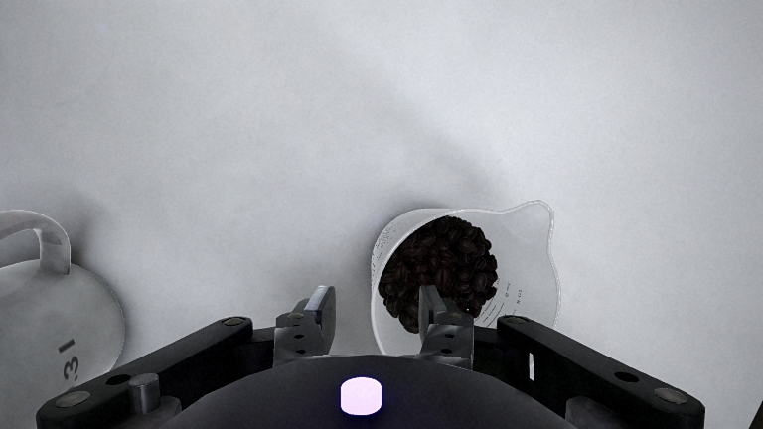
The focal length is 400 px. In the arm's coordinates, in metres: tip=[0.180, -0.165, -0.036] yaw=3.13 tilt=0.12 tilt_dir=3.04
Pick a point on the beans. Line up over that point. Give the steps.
Beans: pixel (477, 233)
Spot straight below the gripper: (371, 287)
Error right in the image ≈ 0.057 m
Error up in the image ≈ 0.027 m
Image right, in the arm's axes = (cos(yaw), sin(yaw)) = (cos(3.13), sin(3.13)) = (-1.000, 0.012)
Image up, in the arm's axes = (-sin(yaw), cos(yaw)) = (-0.012, -1.000)
Move = error right × image right + error up × image up = 0.057 × (-1.000, 0.012) + 0.027 × (-0.012, -1.000) = (-0.057, -0.026) m
New position = tip + move = (0.180, -0.165) + (-0.057, -0.026) = (0.123, -0.191) m
Distance to move = √((-0.057)² + (-0.026)²) = 0.063 m
Lined up before the move (within 0.02 m)? 0.063 ≥ 0.02, so no
